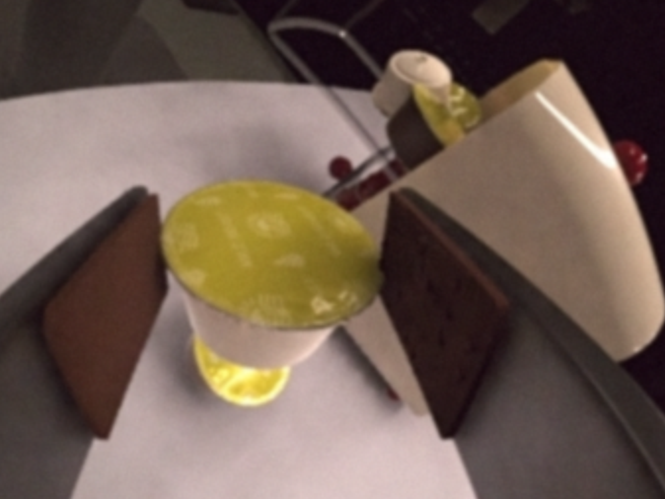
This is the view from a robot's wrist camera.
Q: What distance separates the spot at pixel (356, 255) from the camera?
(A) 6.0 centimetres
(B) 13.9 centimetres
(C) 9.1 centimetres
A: C
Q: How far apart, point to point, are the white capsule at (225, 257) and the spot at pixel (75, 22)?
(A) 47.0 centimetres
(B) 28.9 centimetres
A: A
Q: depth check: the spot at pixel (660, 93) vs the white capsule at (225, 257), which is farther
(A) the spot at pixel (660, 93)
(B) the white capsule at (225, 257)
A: A
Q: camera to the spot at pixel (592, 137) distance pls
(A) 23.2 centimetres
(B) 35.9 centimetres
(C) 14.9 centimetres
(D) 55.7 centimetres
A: C
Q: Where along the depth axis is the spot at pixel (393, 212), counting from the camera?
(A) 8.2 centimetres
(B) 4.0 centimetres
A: A
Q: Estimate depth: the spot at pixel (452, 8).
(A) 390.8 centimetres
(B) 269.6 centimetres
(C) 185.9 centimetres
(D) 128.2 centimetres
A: D
